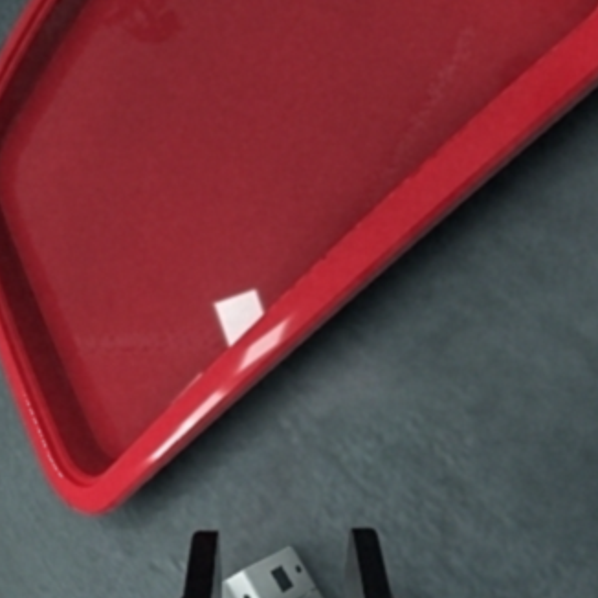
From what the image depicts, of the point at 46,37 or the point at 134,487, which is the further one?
the point at 46,37

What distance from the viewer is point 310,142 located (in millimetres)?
201

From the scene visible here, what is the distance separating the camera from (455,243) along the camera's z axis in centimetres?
17.3

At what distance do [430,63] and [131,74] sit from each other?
0.486 ft

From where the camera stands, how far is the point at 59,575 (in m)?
0.295

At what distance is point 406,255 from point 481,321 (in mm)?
32

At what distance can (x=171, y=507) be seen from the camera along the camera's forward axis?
239 millimetres

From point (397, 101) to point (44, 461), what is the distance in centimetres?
22.0

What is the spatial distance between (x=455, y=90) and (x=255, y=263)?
0.092 meters

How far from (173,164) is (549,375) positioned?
16.7cm

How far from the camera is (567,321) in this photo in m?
0.153

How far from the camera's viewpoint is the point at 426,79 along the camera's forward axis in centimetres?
17.7

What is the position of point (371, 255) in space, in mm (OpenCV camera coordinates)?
(20, -12, 161)

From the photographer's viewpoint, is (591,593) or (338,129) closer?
(591,593)

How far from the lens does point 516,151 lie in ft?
0.468

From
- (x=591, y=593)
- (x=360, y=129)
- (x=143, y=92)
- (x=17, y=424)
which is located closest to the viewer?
(x=591, y=593)

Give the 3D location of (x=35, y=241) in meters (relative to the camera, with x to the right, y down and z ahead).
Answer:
(-0.143, -0.036, 0.301)

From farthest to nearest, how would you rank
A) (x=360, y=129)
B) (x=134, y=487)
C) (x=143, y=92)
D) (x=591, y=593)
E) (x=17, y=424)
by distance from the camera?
1. (x=17, y=424)
2. (x=143, y=92)
3. (x=134, y=487)
4. (x=360, y=129)
5. (x=591, y=593)

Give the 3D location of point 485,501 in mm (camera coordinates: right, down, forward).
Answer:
(57, 59, 163)

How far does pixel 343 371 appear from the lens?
194mm

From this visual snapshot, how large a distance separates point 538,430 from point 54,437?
214 mm

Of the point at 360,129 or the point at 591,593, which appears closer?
the point at 591,593

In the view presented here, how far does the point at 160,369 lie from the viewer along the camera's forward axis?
9.45 inches
